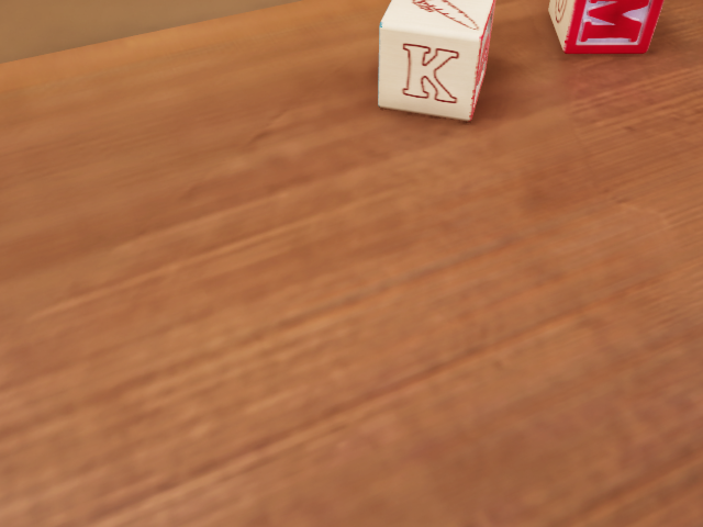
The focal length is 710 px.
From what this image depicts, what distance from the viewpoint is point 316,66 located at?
246 millimetres

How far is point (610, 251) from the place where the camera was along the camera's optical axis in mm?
184

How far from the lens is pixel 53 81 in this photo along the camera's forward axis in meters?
0.24

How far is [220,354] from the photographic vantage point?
6.42 inches

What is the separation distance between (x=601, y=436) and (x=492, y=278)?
0.05 meters

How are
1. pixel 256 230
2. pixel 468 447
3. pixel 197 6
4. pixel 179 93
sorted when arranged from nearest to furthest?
pixel 468 447, pixel 256 230, pixel 179 93, pixel 197 6

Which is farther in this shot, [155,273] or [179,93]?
[179,93]

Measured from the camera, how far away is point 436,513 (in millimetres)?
137

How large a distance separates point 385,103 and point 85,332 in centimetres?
11.5

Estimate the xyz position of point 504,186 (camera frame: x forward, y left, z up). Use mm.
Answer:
(202, -44, 22)

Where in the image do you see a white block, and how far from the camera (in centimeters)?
(422,52), 20.9 centimeters

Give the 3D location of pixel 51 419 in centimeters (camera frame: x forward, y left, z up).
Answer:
(15.2, 6.4, -3.3)

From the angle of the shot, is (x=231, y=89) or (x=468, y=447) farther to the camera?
(x=231, y=89)

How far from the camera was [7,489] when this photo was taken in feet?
0.46

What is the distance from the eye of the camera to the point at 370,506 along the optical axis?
0.452 ft

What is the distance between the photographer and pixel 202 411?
0.501ft

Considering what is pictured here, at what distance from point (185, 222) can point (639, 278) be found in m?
0.12
